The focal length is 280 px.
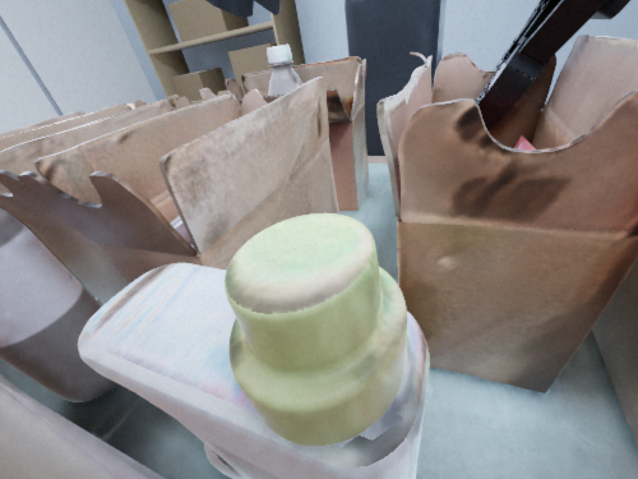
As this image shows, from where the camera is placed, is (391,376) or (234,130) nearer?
(391,376)

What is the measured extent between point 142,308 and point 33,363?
18.3 centimetres

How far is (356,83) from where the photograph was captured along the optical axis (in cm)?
34.6

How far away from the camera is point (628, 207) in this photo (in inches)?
4.35

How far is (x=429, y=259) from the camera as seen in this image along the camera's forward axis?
6.37 inches

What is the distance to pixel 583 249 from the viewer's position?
0.416 feet

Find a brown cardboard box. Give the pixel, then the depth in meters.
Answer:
(573,224), 0.122 meters

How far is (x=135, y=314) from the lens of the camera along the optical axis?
0.384 feet

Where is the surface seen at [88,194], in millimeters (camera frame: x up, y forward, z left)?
(30, 202, 160)

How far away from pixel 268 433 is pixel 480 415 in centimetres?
18.8

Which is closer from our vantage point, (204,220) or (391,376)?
(391,376)

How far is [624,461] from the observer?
0.155 meters

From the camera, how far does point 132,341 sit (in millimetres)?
105

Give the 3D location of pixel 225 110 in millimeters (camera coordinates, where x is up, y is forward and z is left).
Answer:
(136, 308, 99)

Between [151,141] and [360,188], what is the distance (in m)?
0.297

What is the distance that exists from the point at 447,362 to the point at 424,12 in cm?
58.0

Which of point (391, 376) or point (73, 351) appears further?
point (73, 351)

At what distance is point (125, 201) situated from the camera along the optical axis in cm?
14.0
